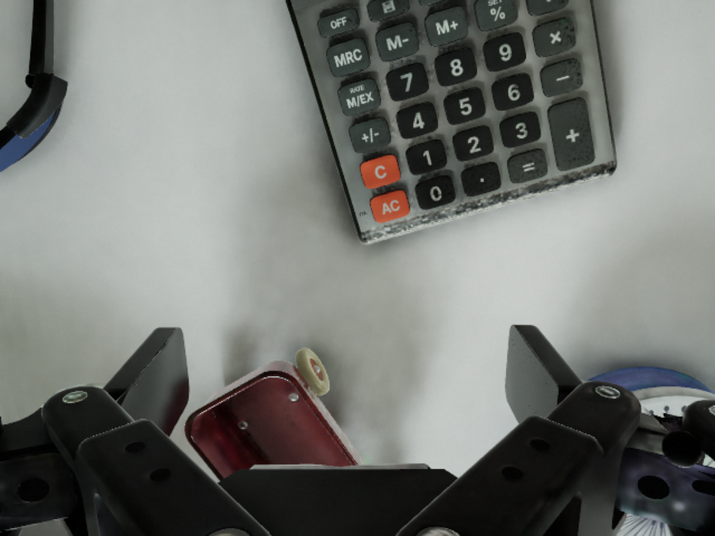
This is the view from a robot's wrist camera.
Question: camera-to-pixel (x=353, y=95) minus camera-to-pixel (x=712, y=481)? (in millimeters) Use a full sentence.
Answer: Seen from the camera, pixel (x=353, y=95) lies further off than pixel (x=712, y=481) by about 110 mm.

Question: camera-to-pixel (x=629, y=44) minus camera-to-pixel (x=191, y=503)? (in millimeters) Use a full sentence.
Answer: Seen from the camera, pixel (x=629, y=44) lies further off than pixel (x=191, y=503) by about 148 mm.

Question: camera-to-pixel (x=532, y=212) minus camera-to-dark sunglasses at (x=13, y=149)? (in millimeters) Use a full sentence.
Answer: Seen from the camera, pixel (x=532, y=212) lies further off than the dark sunglasses at (x=13, y=149) by about 38 mm.

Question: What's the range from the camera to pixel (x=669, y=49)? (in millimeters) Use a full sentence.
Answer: The distance between the lens and pixel (x=669, y=49) is 225 mm.

